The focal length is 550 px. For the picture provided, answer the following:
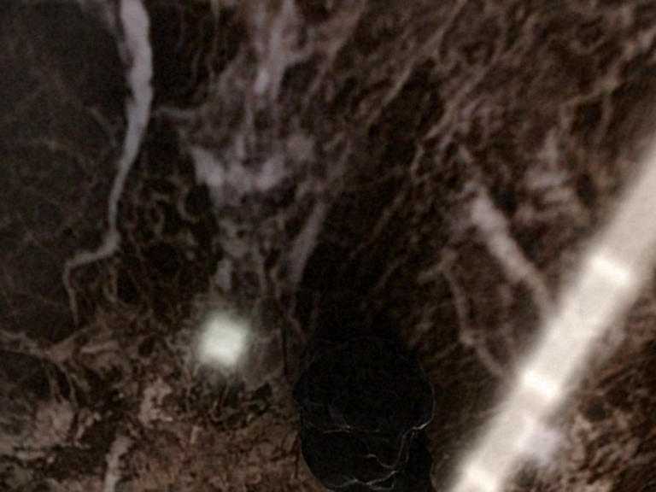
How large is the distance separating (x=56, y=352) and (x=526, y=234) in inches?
4.44

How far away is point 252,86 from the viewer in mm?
108

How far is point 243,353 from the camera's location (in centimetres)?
13.2

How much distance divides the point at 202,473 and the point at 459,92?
11.5 cm

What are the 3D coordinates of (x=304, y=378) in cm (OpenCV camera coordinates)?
(-0.5, 2.8, 11.7)

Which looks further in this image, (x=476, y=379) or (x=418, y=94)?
(x=476, y=379)

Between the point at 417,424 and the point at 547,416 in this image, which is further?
the point at 547,416

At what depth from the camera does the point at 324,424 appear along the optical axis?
114mm

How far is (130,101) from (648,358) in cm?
12.6

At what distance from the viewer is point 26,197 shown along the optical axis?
0.119m

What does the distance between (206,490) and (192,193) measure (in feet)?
0.273

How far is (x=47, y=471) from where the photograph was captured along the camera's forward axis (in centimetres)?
14.9

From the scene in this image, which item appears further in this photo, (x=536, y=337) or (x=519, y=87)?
(x=536, y=337)

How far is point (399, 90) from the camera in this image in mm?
107

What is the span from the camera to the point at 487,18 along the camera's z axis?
0.333ft

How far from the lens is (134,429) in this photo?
14.2 centimetres

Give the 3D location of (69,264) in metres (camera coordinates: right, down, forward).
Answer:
(-0.058, 0.004, 0.125)

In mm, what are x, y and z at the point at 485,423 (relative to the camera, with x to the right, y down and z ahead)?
(39, 43, 136)

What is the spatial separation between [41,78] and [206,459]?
99 millimetres

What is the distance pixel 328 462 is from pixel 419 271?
4.6 centimetres

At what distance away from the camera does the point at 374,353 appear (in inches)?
4.57
